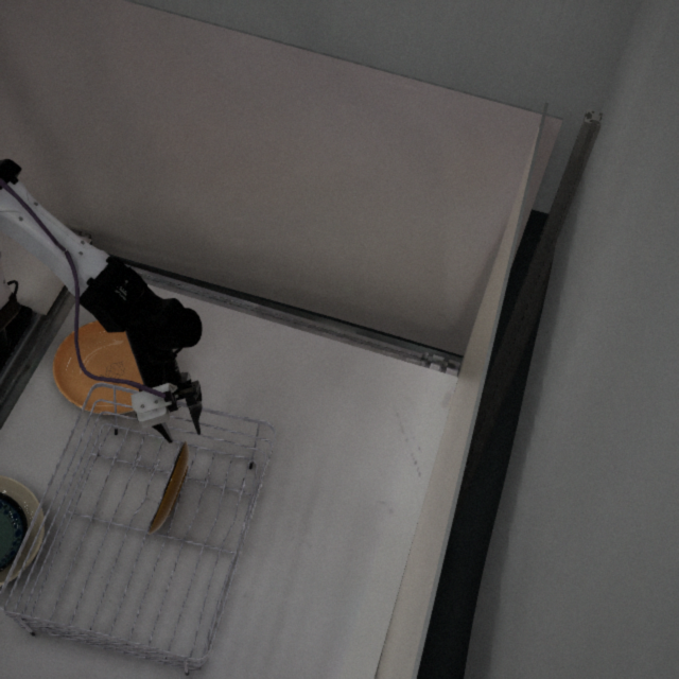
Which sits in front relative to the camera, the small brown plate located at (160, 517) or the surface at (464, 615)? Tell me briefly.
Answer: The small brown plate located at (160, 517), I think.
I need to know which of the white wire dish rack located at (67, 630) and the surface at (24, 390) is farther from the camera. Tell me briefly.
Answer: Looks like the surface at (24, 390).
Estimate the real-world distance between the surface at (208, 466) and the white wire dish rack located at (67, 630). (in feet) Tell me briefly.
Answer: Looks like 1.2 feet.
I'm wondering how far the surface at (464, 615) is from the small brown plate located at (160, 517). (in feet) Tell me briefly.
Answer: It's about 3.7 feet.
How far from the camera would you say the surface at (126, 370) is, in feet? Tell me briefly.
Answer: Its depth is about 6.2 feet.
how far apart the surface at (126, 370) and the surface at (9, 214)
(in feet) Tell me briefly.
Answer: Looks like 1.5 feet.
Figure out whether the surface at (9, 214) or the surface at (129, 437) is nearer the camera. Tell me briefly.
Answer: Going with the surface at (9, 214).
The surface at (208, 466) is how far from the camera, in feet? Tell me briefly.
Answer: Estimated at 5.9 feet.
